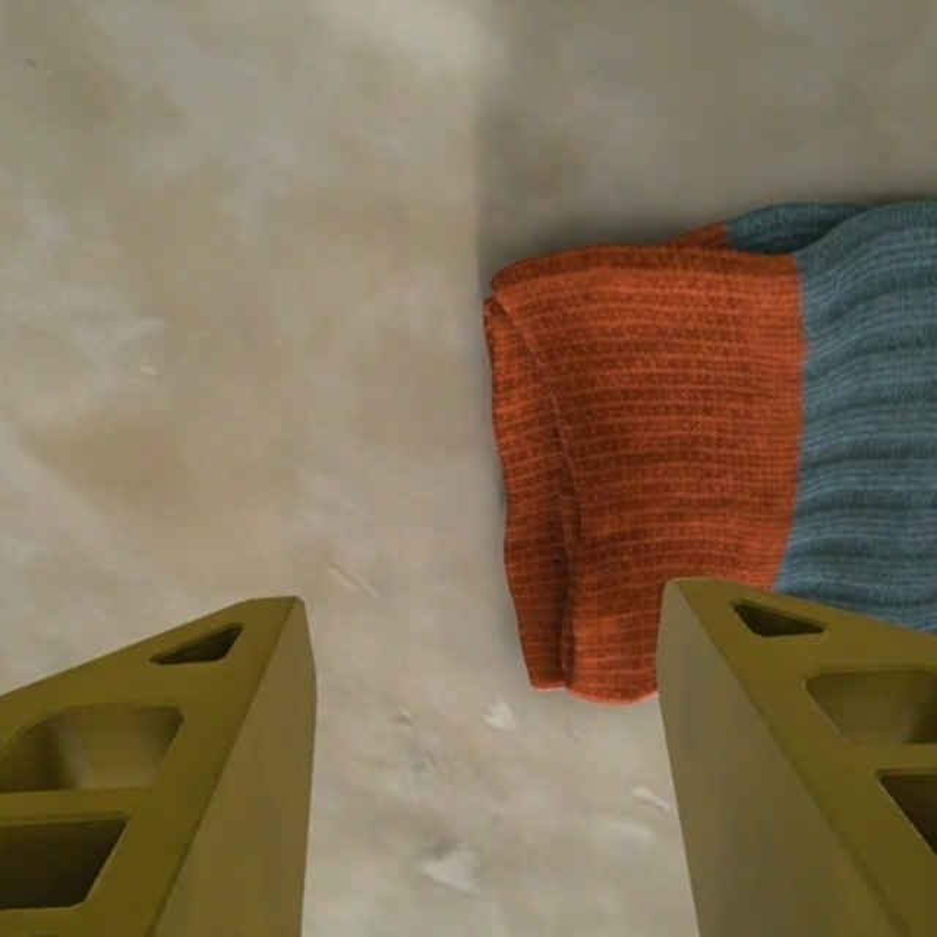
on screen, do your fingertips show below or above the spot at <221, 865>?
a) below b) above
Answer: b)
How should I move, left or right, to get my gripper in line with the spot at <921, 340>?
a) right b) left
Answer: a)
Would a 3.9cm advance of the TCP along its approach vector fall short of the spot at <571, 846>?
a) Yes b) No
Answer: a)
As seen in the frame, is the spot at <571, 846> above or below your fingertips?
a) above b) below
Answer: b)
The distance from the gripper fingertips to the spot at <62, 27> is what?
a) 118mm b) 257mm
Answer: a)
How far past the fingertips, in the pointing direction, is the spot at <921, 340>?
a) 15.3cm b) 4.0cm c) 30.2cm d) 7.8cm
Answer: d)
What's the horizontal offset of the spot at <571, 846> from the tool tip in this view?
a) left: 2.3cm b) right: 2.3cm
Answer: b)
